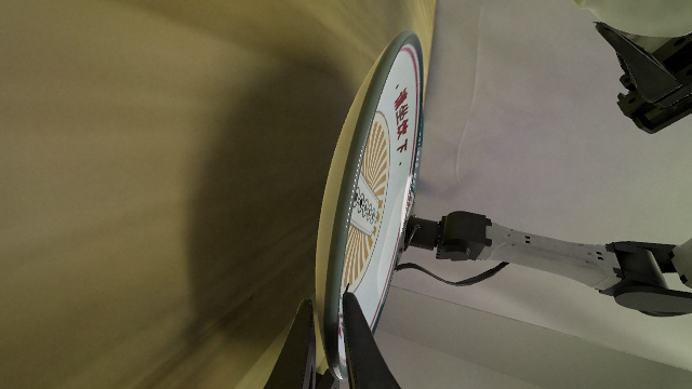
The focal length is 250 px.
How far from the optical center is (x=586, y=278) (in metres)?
0.41

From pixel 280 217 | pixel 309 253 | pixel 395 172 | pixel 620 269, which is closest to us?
pixel 280 217

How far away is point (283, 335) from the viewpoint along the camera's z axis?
14.9 centimetres

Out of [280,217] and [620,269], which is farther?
[620,269]

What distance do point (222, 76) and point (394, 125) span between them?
12.7cm

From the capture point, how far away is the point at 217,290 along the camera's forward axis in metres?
0.10

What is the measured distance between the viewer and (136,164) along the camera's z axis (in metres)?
0.07

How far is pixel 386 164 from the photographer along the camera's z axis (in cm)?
20.0

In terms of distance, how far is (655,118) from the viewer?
222mm

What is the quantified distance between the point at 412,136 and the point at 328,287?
0.17 metres

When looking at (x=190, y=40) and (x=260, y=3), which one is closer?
(x=190, y=40)

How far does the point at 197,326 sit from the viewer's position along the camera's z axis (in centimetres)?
9.0

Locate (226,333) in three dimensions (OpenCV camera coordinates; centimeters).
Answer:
(-5.1, 5.9, 10.4)

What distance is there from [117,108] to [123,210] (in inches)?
1.00

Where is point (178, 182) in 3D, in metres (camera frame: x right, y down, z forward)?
(-0.052, -0.004, 0.076)

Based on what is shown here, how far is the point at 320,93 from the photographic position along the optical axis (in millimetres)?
147
